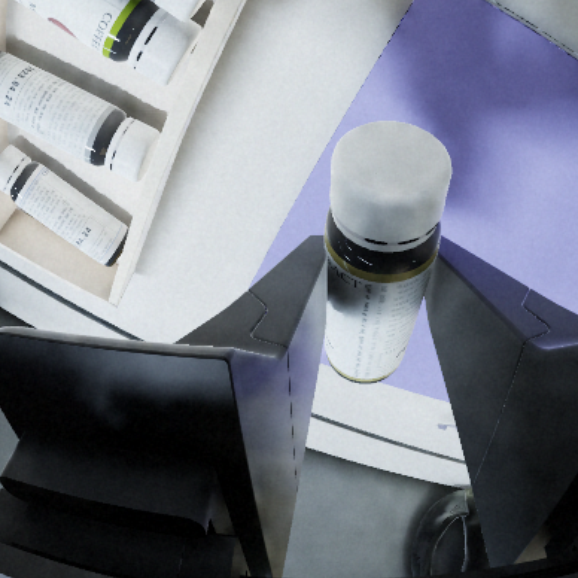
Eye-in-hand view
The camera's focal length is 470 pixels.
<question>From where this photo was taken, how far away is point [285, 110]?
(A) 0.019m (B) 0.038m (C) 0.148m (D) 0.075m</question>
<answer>C</answer>
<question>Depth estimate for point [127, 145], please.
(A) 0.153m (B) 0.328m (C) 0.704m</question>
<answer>A</answer>
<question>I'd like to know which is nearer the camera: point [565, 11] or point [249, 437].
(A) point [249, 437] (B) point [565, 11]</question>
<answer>A</answer>
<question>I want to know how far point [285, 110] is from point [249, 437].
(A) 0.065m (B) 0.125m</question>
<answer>B</answer>
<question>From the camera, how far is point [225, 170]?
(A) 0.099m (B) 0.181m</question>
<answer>B</answer>
